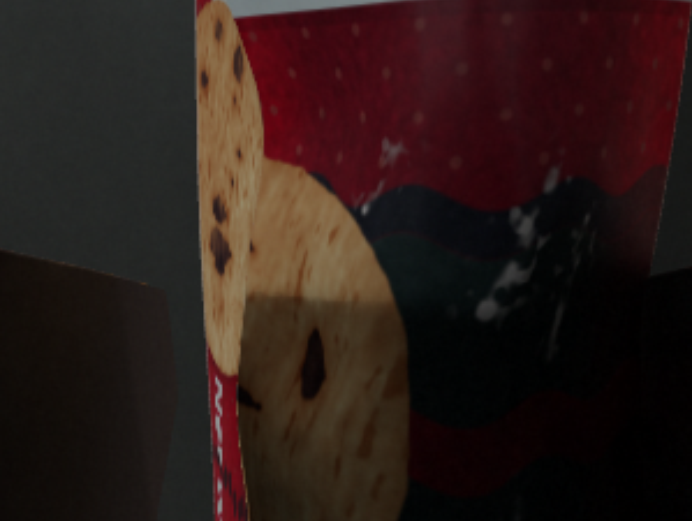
1. Guess how far point (420, 241) is from the lens. Tell me briefly.
6.8 centimeters from the camera.
2. am i right that point (10, 197) is further from camera than point (531, 431)
(yes/no)
Yes.
3. What's the depth to point (616, 482)? Tell me briefly.
Approximately 7.7 centimeters.
4. Tell me the distance from the viewpoint to point (554, 436). Answer in a sentence.
The depth is 7.2 centimeters.
5. Work out how far point (616, 482) is from point (10, 197). Tell me briefly.
Looks like 20.9 centimeters.
